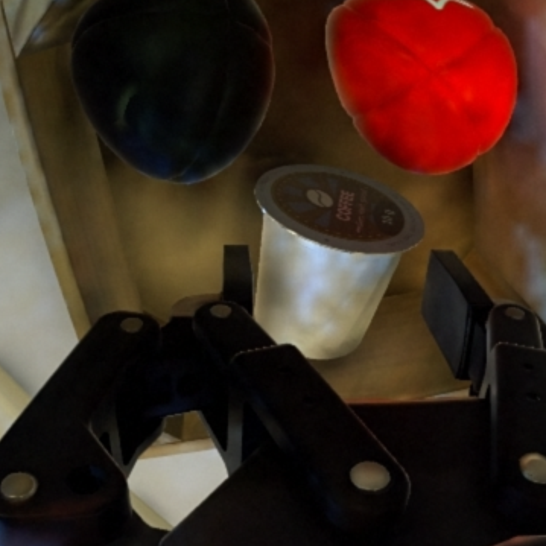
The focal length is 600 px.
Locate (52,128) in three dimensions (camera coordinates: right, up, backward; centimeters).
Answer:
(-5.3, 3.5, -13.5)

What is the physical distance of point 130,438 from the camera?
0.390 feet

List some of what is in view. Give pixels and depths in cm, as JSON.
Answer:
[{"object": "red juggling ball", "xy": [400, 60], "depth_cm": 12.7}, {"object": "black juggling ball", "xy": [178, 73], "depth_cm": 12.3}]

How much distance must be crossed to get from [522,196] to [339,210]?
0.176 feet

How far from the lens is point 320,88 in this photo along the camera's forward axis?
179mm

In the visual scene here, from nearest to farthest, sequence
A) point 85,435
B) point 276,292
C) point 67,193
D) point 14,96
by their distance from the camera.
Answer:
point 85,435, point 14,96, point 67,193, point 276,292

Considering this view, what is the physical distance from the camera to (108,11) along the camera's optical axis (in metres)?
0.125

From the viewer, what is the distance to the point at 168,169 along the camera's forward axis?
5.54 inches

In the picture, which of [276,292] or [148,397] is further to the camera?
[276,292]

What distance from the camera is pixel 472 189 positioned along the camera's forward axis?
0.199 m

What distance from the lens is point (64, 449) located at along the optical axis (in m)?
0.083

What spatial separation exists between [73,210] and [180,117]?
0.038 metres

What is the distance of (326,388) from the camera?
94 millimetres

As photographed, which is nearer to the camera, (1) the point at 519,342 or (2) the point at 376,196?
(1) the point at 519,342

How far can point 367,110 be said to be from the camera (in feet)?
0.476

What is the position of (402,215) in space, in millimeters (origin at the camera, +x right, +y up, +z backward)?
(38, 17, -172)

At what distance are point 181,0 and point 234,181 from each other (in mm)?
75

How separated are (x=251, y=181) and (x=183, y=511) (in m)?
0.162
